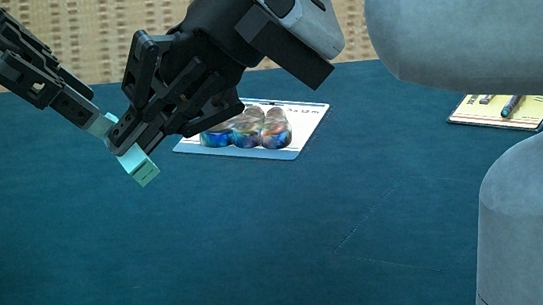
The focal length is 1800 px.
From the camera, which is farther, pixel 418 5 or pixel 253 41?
pixel 253 41

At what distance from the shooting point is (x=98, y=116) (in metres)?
1.459

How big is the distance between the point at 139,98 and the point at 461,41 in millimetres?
448

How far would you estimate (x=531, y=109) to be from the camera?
1.918 metres

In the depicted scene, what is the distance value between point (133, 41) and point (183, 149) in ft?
1.279

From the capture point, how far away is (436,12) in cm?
106.3

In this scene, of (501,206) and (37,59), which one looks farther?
(37,59)

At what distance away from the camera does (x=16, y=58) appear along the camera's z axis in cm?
139.0

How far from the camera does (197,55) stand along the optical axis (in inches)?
57.53

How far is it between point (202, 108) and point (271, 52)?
0.129 meters

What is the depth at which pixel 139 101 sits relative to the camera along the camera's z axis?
1.455 meters

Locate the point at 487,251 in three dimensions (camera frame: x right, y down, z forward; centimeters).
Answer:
(13.8, 6.3, 114.4)

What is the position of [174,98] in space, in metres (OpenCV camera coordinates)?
(-0.079, -0.044, 1.468)

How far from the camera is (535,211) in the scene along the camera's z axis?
3.625ft

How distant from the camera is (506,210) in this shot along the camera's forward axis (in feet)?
3.671

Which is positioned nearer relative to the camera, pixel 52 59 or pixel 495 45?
pixel 495 45

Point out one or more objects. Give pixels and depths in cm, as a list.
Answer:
- flared strip [141, 170]: 146.8 cm
